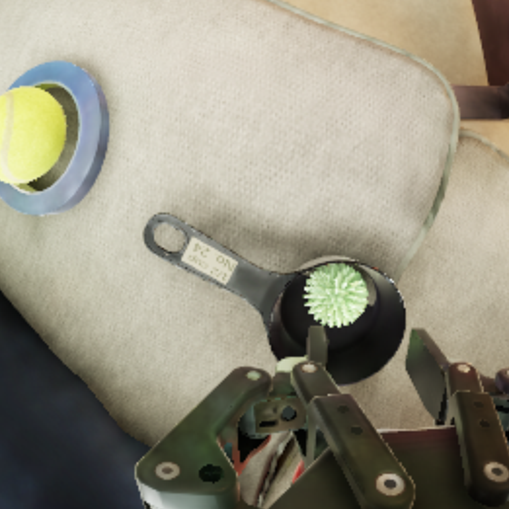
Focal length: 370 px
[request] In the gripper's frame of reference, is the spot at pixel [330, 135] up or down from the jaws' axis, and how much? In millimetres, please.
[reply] 99mm up
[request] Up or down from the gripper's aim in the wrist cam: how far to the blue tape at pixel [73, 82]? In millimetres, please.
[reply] 147mm up
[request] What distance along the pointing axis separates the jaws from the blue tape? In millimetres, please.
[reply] 58mm
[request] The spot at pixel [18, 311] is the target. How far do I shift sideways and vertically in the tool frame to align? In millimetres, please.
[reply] 269mm to the left / 17mm down
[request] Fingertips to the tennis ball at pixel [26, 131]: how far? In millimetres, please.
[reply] 222mm
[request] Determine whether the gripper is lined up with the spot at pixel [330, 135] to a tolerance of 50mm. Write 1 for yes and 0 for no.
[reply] 0
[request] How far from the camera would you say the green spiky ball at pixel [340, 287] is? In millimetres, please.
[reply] 222mm
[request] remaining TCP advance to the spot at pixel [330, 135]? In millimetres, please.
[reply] 55mm
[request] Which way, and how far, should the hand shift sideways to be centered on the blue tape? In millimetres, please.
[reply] 176mm to the left
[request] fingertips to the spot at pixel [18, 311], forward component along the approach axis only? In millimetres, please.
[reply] 78mm
